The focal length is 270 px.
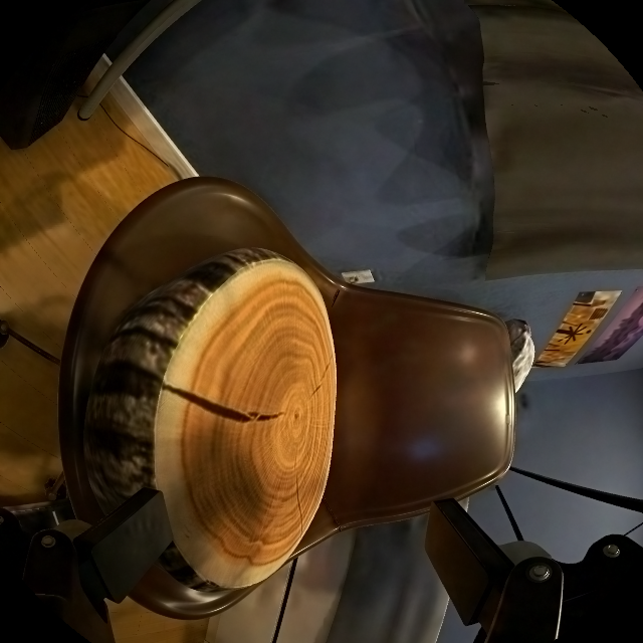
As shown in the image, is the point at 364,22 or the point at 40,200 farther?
the point at 40,200

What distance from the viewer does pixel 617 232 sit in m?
0.424

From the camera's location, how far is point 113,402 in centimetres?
11.3

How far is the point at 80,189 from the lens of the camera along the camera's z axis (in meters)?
0.422

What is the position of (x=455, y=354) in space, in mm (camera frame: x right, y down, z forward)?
(266, 65, 494)

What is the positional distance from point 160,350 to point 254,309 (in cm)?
8.8

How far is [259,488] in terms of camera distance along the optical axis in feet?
0.679

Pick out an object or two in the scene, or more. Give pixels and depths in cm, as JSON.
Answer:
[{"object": "log print round cushion", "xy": [188, 408], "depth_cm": 14.5}]

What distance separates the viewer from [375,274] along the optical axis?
3.322ft

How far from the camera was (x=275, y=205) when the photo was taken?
31.63 inches

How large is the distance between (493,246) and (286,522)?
77.9 cm

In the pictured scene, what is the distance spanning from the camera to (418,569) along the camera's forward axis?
517 millimetres

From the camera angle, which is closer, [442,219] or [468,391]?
[468,391]

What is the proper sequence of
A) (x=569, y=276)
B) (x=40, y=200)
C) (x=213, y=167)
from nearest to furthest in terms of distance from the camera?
(x=40, y=200) → (x=213, y=167) → (x=569, y=276)

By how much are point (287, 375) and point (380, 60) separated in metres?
0.635

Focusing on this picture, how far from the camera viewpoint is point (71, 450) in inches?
4.94

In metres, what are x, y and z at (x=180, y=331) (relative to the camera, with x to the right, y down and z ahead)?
(-0.080, 0.005, 0.141)

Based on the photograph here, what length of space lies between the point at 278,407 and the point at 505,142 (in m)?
0.662
